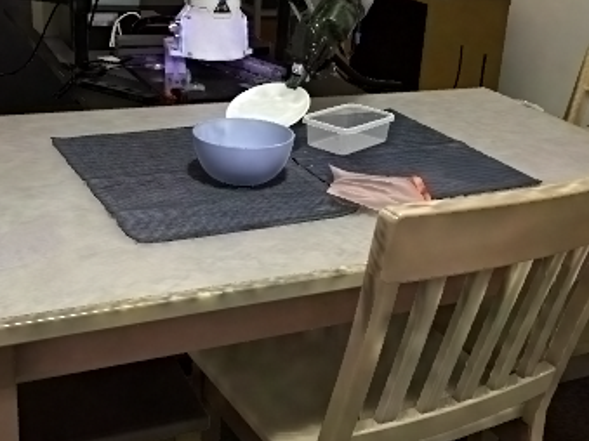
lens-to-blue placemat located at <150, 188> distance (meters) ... 1.3
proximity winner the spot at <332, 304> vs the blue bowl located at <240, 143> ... spot at <332, 304>
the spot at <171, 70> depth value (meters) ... 1.8
